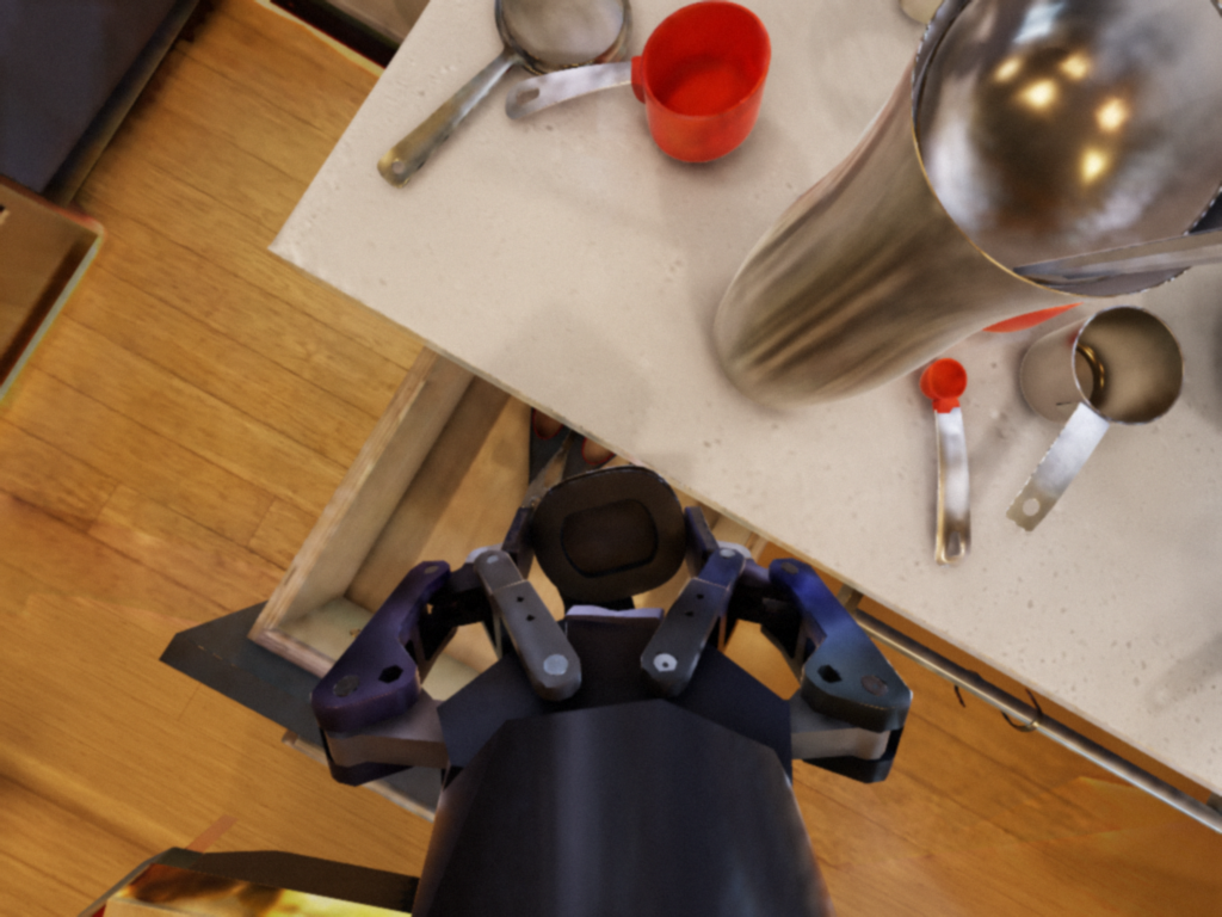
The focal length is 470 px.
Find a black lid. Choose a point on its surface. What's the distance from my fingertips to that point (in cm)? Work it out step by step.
Where the fingertips would meet: at (609, 521), depth ≈ 21.3 cm
Black lid: at (586, 548), depth ≈ 19.8 cm
Ahead = object depth - fingertip depth = 19.8 - 21.3 = -1.5 cm
Right of the fingertips ≈ -1.0 cm
Down from the fingertips ≈ 1.0 cm
Distance = sqrt(ahead^2 + right^2 + down^2) = sqrt((-1.5)^2 + (-1.0)^2 + 1.0^2) = 2.1 cm
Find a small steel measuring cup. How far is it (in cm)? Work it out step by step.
Location: (1116, 364)
Opposite edges: (1027, 352), (1101, 436)
Size in pixels = sqrt((1101 - 1027)^2 + (436 - 352)^2) = 112 px
True size ≈ 5.7 cm
Distance = focal length * true size / size in pixels = 470 * 5.7 / 112 = 23.9 cm
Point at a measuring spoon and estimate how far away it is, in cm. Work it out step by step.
Location: (943, 391)
Opposite edges: (942, 358), (948, 568)
Size in pixels = sqrt((948 - 942)^2 + (568 - 358)^2) = 210 px
True size ≈ 11.5 cm
Distance = focal length * true size / size in pixels = 470 * 11.5 / 210 = 25.7 cm
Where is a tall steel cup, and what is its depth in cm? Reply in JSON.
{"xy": [869, 282], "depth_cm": 13.7}
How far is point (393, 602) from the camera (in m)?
0.14
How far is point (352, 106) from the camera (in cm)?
117.9
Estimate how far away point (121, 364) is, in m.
1.11
